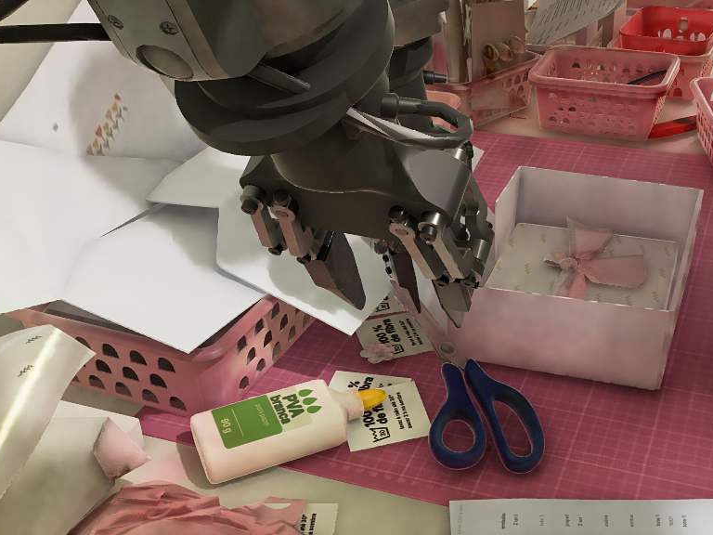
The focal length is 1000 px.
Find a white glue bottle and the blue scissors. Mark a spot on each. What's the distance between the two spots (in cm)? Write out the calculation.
White glue bottle: pixel (282, 437), depth ≈ 67.4 cm
Blue scissors: pixel (460, 399), depth ≈ 69.9 cm
Difference in the image plane ≈ 12.2 cm
Depth difference = 69.9 - 67.4 = 2.5 cm
Straight-line distance = √(difference in the image plane² + depth difference²) = √(12.2² + 2.5²) = 12.5 cm
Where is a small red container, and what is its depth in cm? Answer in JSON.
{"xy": [659, 19], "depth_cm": 134.9}
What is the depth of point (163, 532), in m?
0.590
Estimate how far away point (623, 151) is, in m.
1.126
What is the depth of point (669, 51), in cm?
123.3
